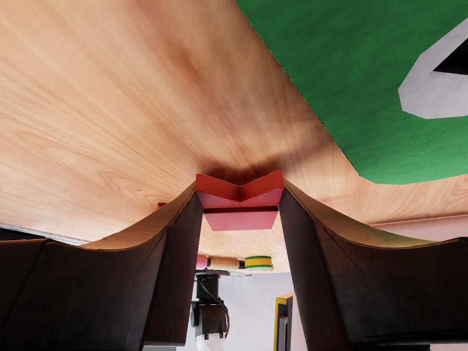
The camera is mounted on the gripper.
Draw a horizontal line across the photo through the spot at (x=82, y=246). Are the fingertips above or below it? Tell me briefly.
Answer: In the photo, the fingertips are above the spot at (x=82, y=246).
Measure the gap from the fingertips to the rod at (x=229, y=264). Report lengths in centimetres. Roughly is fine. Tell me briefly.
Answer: About 38 centimetres straight-line.
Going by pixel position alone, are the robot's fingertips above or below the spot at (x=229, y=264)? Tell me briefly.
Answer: The robot's fingertips appear above the spot at (x=229, y=264) in the image.
